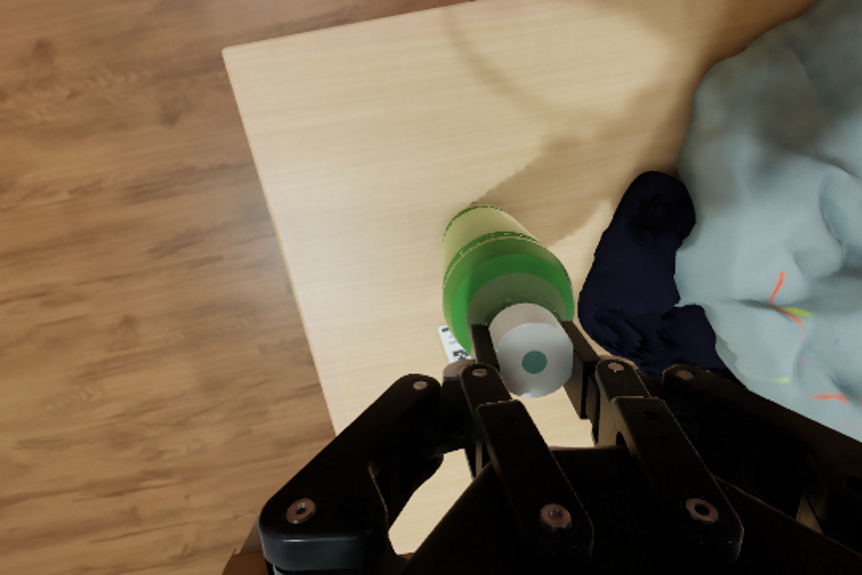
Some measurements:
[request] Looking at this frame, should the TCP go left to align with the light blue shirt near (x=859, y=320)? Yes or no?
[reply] No
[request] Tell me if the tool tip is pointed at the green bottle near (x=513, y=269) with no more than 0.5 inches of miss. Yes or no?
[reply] No
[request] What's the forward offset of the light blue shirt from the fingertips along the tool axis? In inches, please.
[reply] 2.8
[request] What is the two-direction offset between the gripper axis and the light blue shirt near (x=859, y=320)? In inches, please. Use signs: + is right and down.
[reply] (8.8, 0.8)
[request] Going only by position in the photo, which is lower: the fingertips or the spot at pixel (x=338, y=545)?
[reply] The spot at pixel (x=338, y=545)
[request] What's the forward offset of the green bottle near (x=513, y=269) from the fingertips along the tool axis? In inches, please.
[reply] 0.5
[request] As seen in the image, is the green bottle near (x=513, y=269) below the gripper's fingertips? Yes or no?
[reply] No
